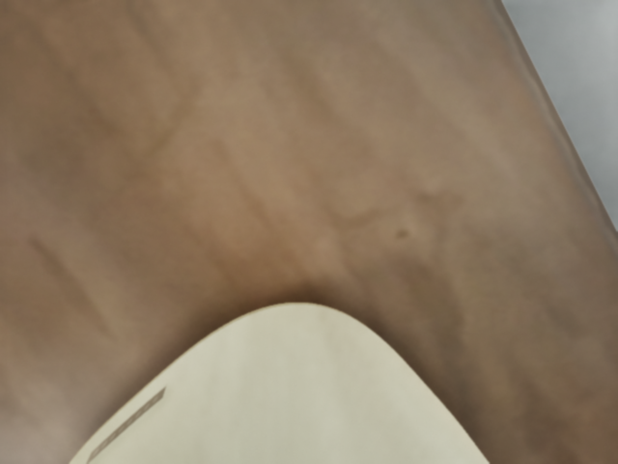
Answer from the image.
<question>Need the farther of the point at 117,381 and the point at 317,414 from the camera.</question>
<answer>The point at 117,381</answer>
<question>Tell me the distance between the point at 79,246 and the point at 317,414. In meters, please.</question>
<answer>About 0.109 m</answer>
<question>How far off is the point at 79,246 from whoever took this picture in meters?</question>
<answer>About 0.181 m</answer>
